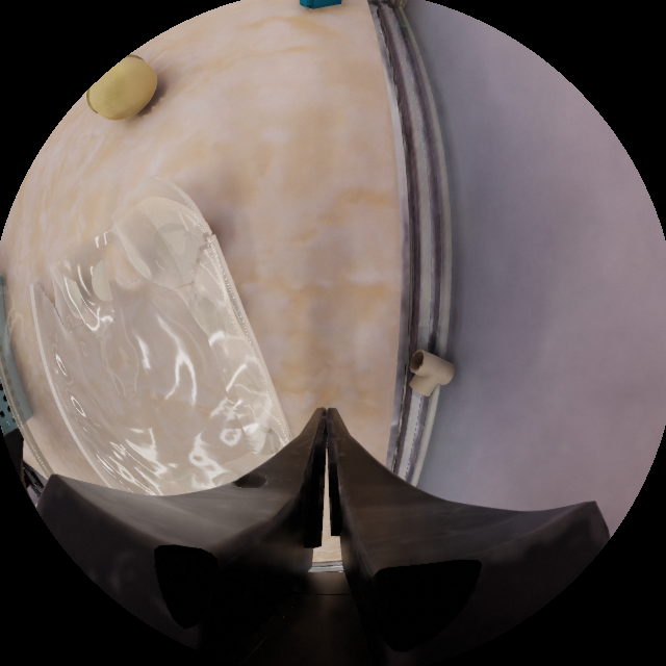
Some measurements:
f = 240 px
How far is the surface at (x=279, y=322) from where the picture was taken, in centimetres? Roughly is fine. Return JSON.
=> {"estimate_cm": 12}
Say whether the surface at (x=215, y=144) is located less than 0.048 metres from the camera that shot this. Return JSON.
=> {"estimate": false}
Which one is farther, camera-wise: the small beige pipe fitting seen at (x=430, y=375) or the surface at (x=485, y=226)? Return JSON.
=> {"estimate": "small beige pipe fitting seen at (x=430, y=375)"}
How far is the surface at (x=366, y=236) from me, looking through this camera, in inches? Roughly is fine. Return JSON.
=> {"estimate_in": 5}
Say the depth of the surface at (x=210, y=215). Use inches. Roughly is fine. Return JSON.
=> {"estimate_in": 4}
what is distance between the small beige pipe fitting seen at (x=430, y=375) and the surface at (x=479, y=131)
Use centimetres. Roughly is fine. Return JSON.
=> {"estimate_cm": 18}
